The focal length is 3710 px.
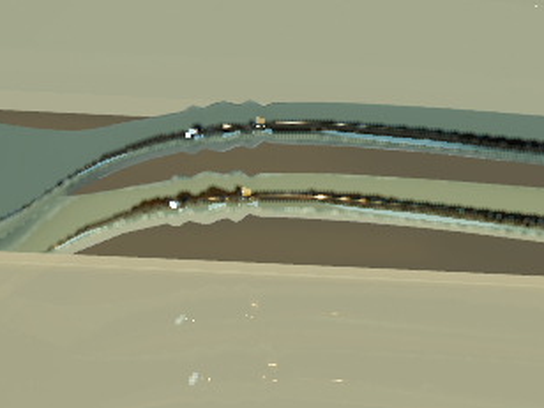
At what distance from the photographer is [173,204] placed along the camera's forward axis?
429 mm

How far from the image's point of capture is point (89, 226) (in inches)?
16.92

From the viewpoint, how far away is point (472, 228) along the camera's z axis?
43.1 cm

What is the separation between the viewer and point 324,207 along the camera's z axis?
43.0 centimetres

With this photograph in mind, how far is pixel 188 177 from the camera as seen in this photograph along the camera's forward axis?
43.3 centimetres

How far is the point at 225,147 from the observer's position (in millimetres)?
438

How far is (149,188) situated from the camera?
17.00 inches

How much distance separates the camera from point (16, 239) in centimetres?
43.2

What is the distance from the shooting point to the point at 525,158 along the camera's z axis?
440 mm
